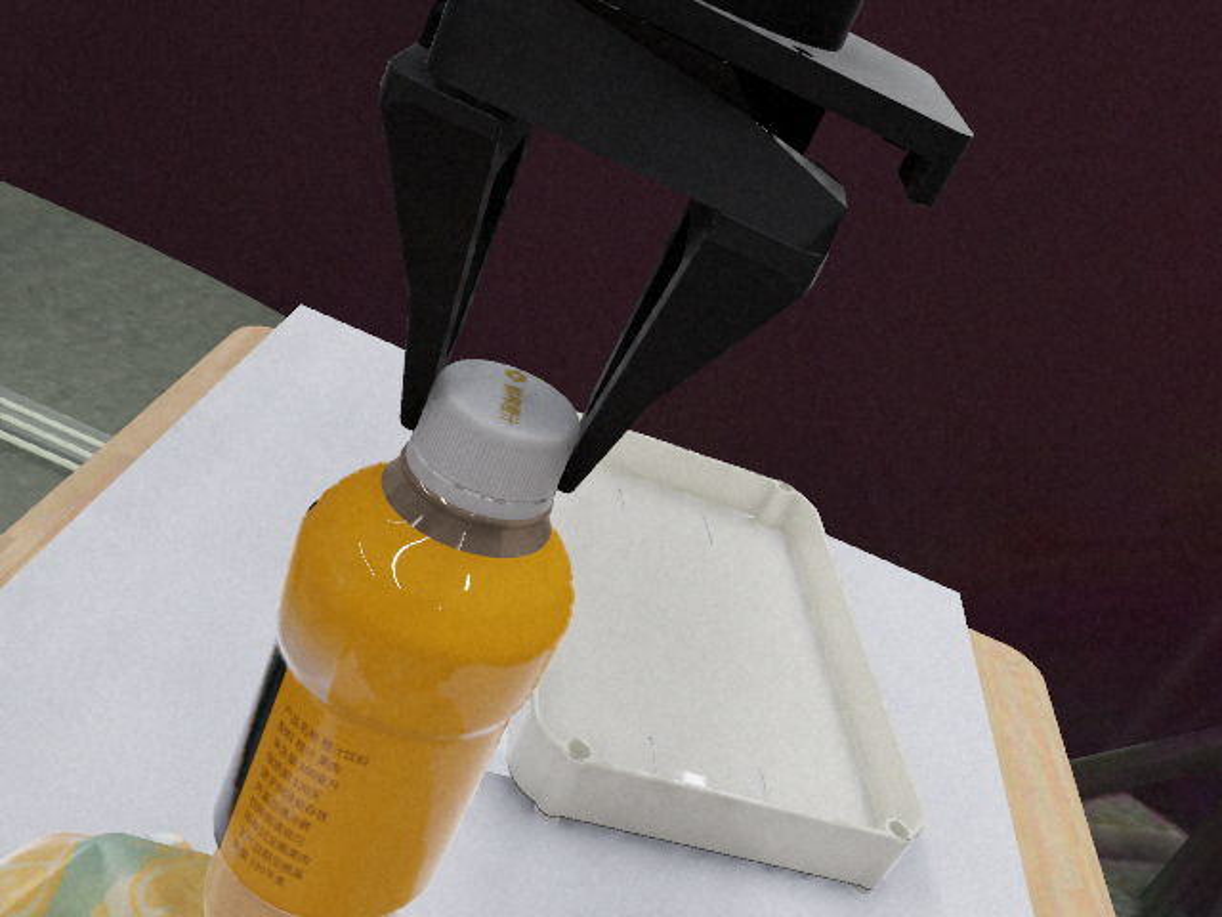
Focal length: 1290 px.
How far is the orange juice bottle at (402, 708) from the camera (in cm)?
26.9
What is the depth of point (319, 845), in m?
0.272
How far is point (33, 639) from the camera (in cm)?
51.5
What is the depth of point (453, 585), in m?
0.248
